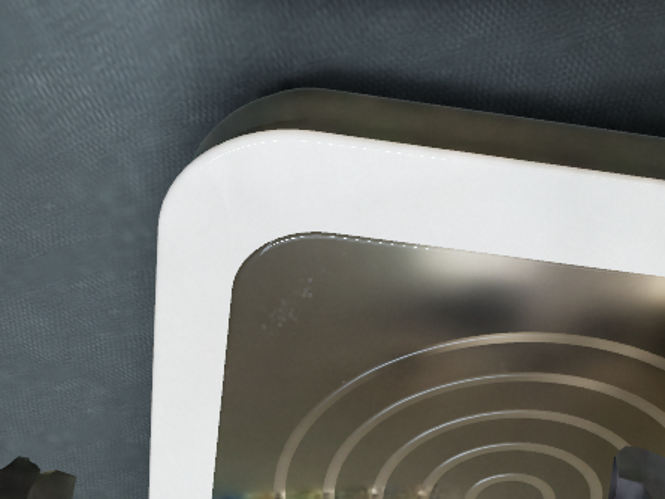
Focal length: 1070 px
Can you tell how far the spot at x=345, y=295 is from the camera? 175 mm.
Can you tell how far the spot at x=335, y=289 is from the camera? 174 mm.
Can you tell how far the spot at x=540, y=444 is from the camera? 198 mm.
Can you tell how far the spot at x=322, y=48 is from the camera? 185 mm.
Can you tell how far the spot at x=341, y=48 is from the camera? 185 mm.
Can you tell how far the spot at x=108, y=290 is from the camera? 222 mm.
